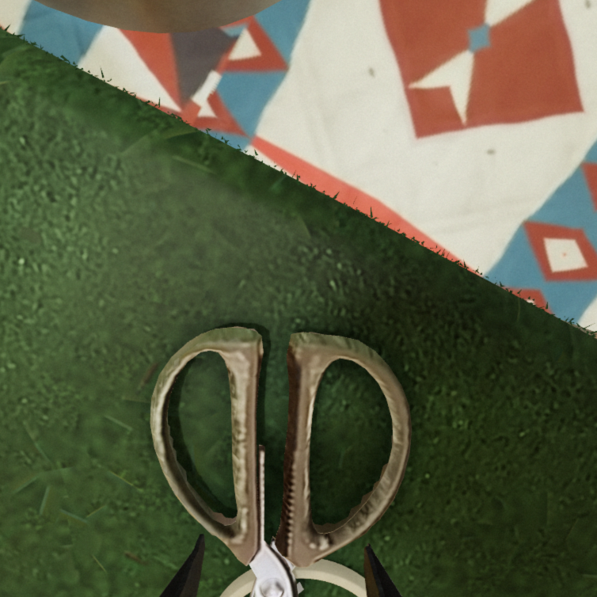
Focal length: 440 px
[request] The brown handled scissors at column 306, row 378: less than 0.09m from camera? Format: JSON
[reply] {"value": false}
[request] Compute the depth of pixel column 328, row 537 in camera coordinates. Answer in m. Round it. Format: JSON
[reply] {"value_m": 0.19}
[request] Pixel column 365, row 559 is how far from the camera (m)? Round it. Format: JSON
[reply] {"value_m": 0.14}
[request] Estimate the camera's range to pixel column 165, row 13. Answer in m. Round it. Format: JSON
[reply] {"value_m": 0.31}
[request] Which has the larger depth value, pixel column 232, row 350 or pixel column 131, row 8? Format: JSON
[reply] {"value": "pixel column 131, row 8"}
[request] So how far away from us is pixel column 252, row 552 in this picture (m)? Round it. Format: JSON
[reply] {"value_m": 0.19}
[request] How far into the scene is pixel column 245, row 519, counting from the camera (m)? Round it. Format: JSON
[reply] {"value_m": 0.18}
